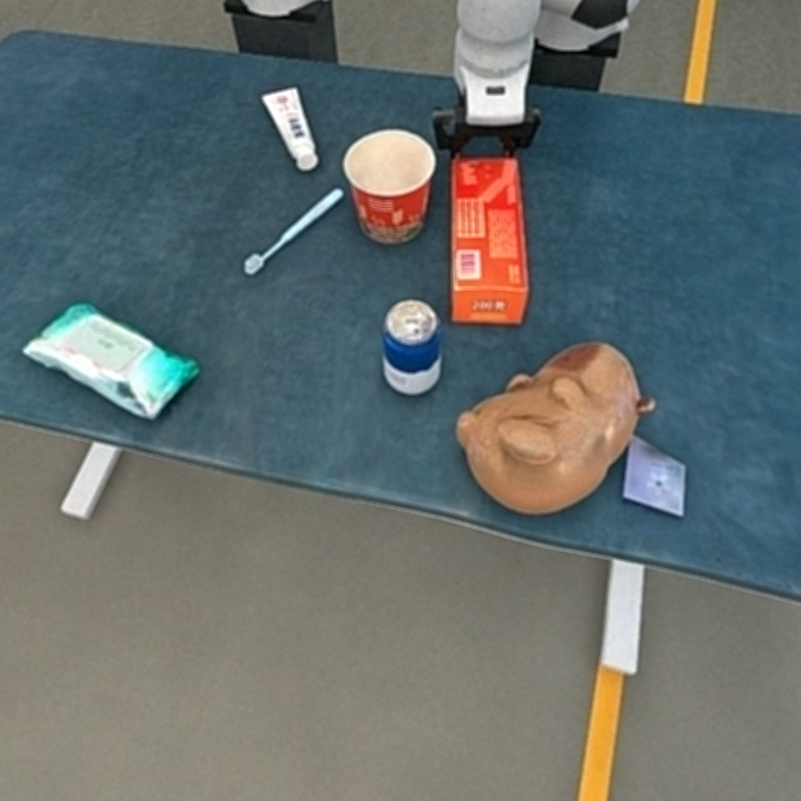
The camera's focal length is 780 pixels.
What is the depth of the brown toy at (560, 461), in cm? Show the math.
Actual size ≈ 16.5 cm
Edges: (489, 494), (633, 428)
Apparent size = √((633 - 489)² + (494 - 428)²) = 158 px
Distance from the camera = focal length × actual size / apparent size = 780 × 16.5 / 158 = 81.5 cm
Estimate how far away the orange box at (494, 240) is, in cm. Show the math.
Actual size ≈ 8.9 cm
Edges: (452, 240), (524, 240)
Apparent size = 524 - 452 = 72 px
Distance from the camera = focal length × actual size / apparent size = 780 × 8.9 / 72 = 96.4 cm
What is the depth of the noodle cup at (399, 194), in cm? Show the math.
Actual size ≈ 14.7 cm
Edges: (380, 131), (412, 238)
Apparent size = √((412 - 380)² + (238 - 131)²) = 112 px
Distance from the camera = focal length × actual size / apparent size = 780 × 14.7 / 112 = 102.4 cm
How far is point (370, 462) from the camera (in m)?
0.867
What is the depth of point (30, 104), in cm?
127.1
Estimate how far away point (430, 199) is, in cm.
108.7
